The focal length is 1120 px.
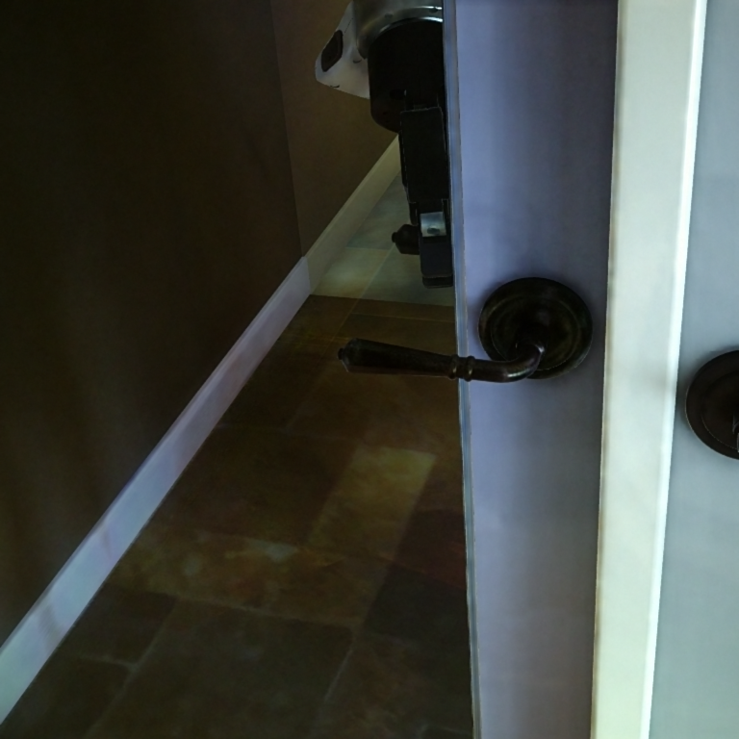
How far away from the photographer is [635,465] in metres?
0.630

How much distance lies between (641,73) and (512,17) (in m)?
0.095

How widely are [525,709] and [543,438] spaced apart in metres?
0.258

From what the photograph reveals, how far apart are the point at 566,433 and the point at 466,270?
0.422 ft

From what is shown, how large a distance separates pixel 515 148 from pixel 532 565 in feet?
1.001

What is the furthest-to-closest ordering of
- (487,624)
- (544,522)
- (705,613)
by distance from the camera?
(487,624) > (544,522) > (705,613)

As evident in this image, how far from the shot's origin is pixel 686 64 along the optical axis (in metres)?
0.505

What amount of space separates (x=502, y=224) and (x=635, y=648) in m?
0.280

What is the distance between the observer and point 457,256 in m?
0.666

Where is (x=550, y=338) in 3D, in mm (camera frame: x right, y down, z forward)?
(107, -18, 665)

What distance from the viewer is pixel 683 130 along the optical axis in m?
0.521

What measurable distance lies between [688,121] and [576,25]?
9.2cm

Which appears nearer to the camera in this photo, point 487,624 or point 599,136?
point 599,136

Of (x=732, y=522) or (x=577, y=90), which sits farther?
(x=732, y=522)

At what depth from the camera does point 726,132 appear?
1.718ft

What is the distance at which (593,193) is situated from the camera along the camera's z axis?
2.036 ft

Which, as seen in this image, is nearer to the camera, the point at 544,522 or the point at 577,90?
the point at 577,90

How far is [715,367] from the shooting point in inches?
22.97

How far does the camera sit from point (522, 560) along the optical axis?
0.778 metres

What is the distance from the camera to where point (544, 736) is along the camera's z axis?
0.871 metres

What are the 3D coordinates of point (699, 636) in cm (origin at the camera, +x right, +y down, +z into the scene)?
(20.4, 16.5, 69.5)

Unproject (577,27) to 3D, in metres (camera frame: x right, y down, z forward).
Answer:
(0.106, -0.175, 0.574)

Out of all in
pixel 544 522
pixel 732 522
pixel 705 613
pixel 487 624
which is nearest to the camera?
pixel 732 522
